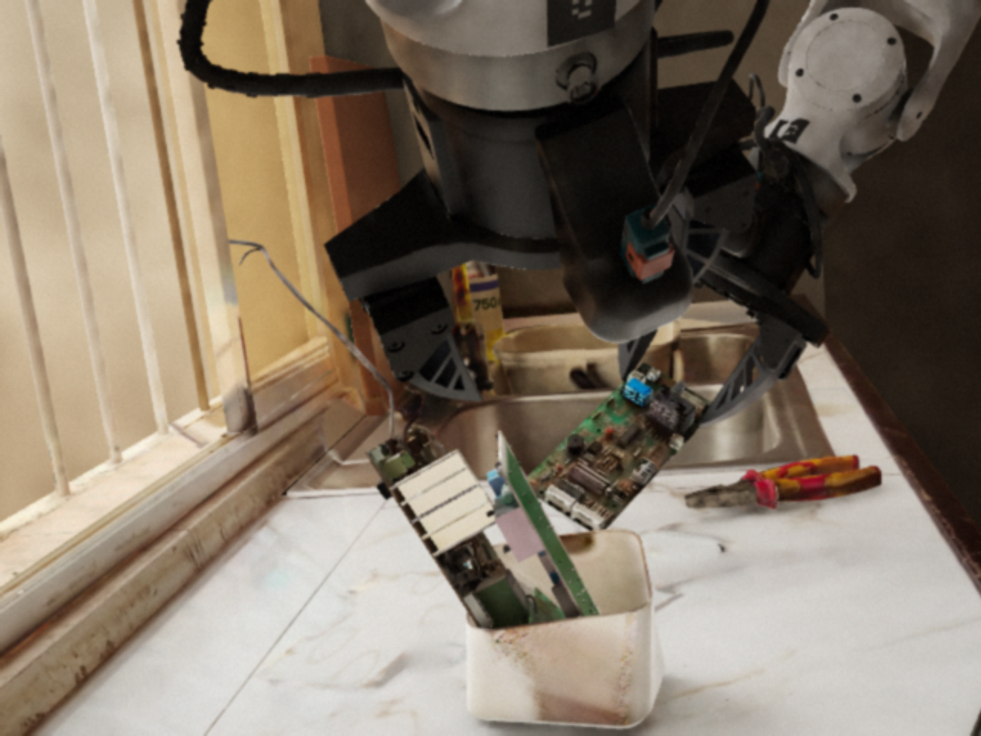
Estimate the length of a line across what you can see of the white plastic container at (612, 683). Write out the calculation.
Physical span ≈ 10.4 cm
Edge pixels: (465, 628), (657, 628)
Apparent span = 657 - 465 = 192 px
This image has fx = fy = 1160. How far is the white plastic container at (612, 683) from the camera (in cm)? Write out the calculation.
Distance from the camera = focal length × physical span / apparent span = 1160 × 10.4 / 192 = 62.8 cm
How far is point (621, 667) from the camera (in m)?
0.608
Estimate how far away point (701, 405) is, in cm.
81.2
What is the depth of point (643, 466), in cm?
77.5
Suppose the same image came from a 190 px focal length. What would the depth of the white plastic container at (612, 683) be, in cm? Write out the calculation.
Distance from the camera = focal length × physical span / apparent span = 190 × 10.4 / 192 = 10.3 cm
